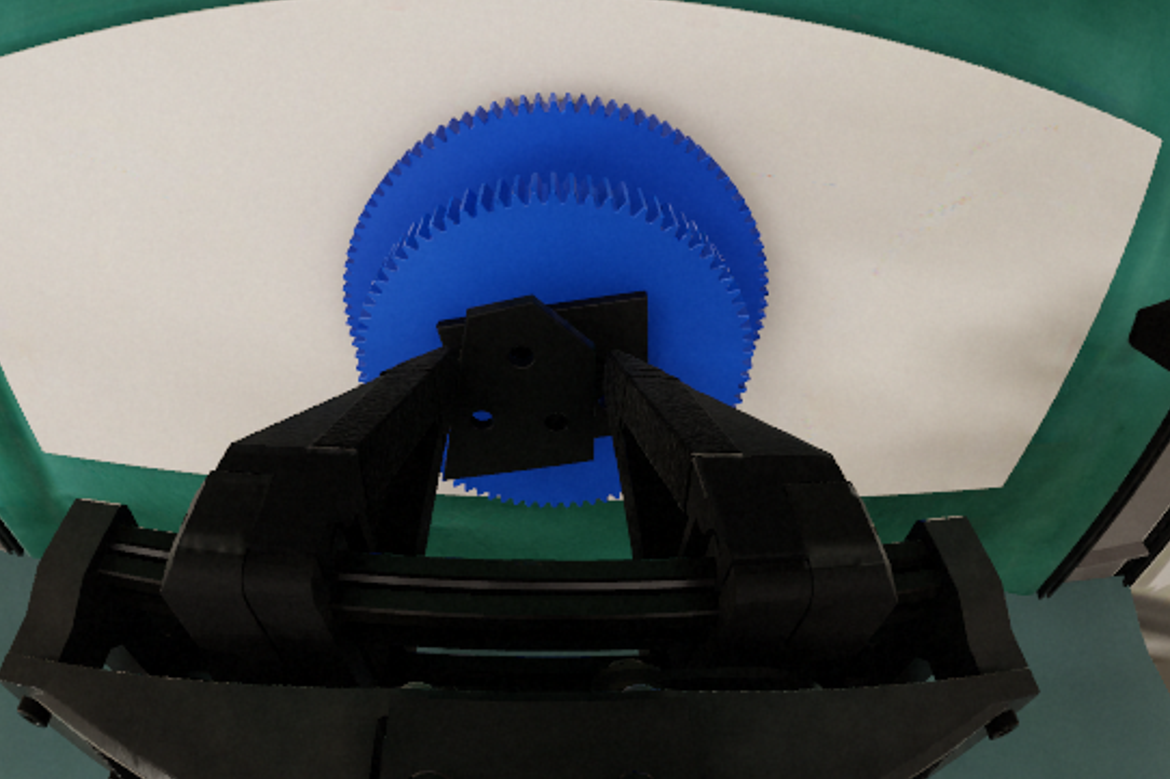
**Question:** How far does the camera sit from the bracket plate at (475, 449)?
**Answer:** 16.7 cm

**Question:** Does the bracket plate at (475, 449) measure less than 2 cm from side to side?
**Answer:** No

